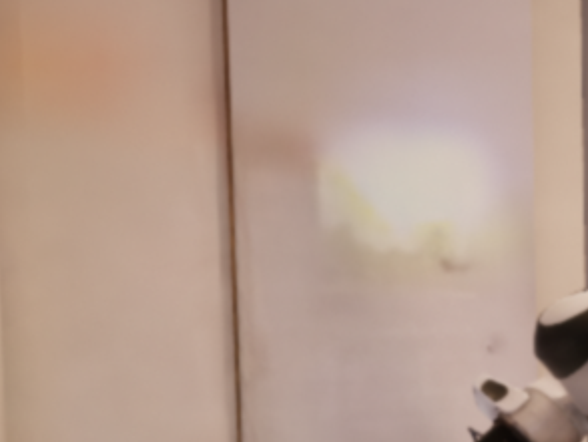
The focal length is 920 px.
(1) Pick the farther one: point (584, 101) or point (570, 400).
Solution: point (584, 101)
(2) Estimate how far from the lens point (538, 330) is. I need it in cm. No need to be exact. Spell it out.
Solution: ninety-seven centimetres
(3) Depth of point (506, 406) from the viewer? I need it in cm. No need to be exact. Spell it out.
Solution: one hundred four centimetres
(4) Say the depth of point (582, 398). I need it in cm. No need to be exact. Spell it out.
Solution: ninety-six centimetres
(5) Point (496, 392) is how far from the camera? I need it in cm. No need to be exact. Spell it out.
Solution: one hundred six centimetres
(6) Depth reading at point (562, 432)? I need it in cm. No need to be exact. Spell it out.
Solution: one hundred one centimetres
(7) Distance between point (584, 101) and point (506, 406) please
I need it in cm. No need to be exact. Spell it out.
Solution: one hundred sixty-one centimetres
